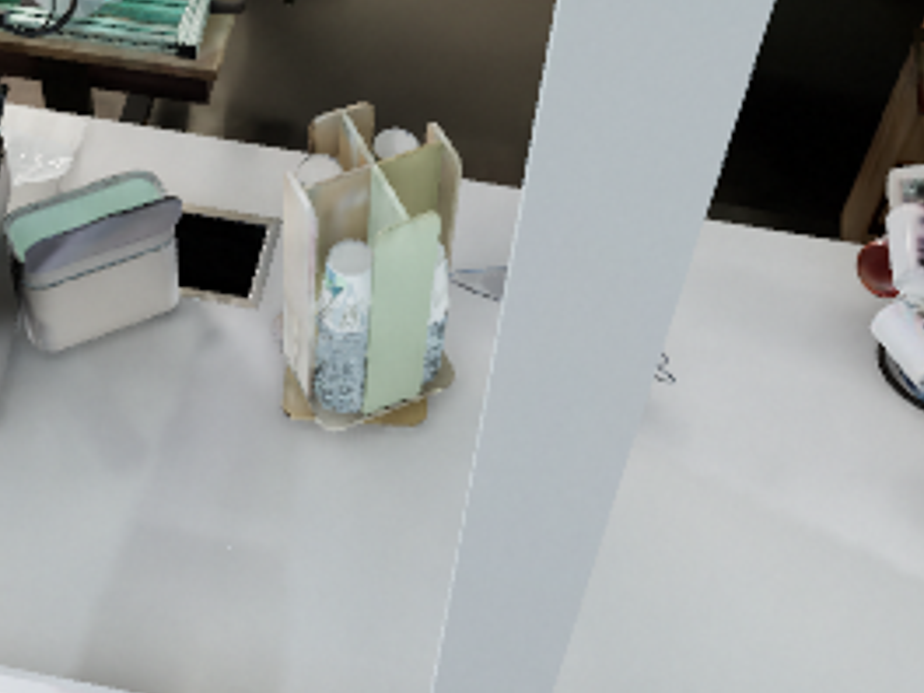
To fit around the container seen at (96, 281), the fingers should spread 0.8 ft.
